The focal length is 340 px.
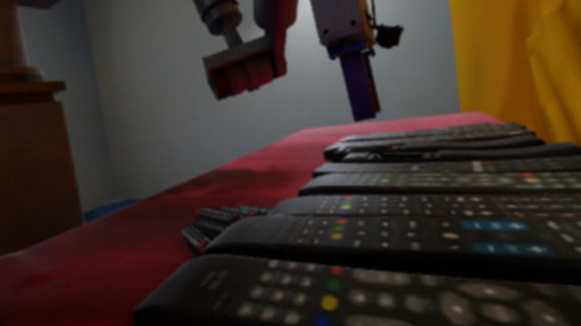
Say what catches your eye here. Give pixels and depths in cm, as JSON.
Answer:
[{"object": "black remote", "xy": [331, 206], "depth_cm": 22.4}]

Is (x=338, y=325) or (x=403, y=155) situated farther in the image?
(x=403, y=155)

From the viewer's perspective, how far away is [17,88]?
0.403 meters

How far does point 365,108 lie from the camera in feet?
1.275

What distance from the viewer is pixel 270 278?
0.146 meters

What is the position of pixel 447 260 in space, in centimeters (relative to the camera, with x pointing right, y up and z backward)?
(5.9, -3.7, -15.3)

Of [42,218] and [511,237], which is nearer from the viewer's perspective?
[511,237]

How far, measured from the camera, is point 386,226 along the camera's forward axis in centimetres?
18.6

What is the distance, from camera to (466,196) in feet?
0.730

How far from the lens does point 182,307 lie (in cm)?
12.6

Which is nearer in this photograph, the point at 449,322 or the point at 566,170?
the point at 449,322

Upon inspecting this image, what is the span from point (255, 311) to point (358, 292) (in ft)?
0.127

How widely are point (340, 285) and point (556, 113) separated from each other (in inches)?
16.39

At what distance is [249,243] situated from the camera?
0.576 ft

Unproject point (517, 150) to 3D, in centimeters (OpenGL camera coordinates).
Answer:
(19.2, 1.3, -34.3)

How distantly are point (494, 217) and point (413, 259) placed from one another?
0.194ft

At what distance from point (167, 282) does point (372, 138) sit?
16.31 inches

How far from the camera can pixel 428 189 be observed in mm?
254
